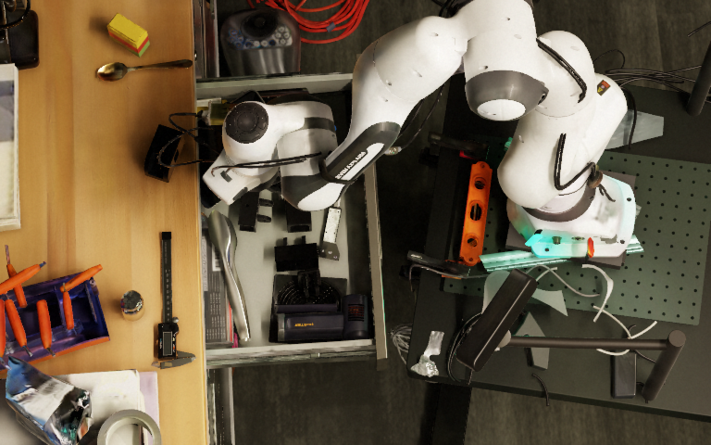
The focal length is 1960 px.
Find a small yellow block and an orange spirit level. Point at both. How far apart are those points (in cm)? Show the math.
Small yellow block: at (129, 31), depth ≈ 343.1 cm
Orange spirit level: at (477, 173), depth ≈ 350.5 cm
Offset across the image ≈ 66.1 cm
Depth offset = 350.5 - 343.1 = 7.4 cm
Distance = √(offset across the image² + depth offset²) = √(66.1² + 7.4²) = 66.5 cm
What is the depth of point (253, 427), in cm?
422.6
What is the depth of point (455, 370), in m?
3.427
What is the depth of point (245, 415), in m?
4.235
